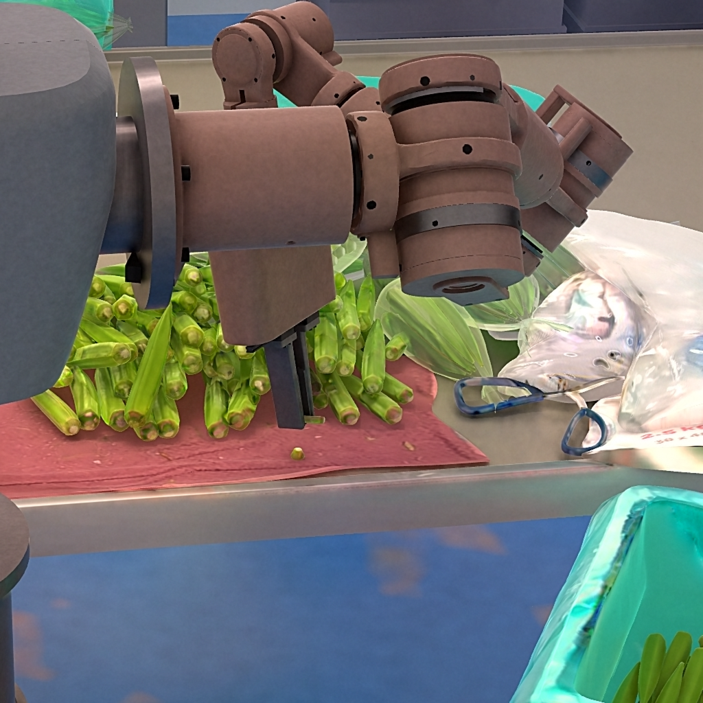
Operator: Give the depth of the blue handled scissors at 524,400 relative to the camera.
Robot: About 218cm.
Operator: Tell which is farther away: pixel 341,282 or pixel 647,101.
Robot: Pixel 647,101.
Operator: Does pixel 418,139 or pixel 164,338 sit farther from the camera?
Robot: Pixel 164,338.
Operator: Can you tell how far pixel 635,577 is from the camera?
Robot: About 202cm.
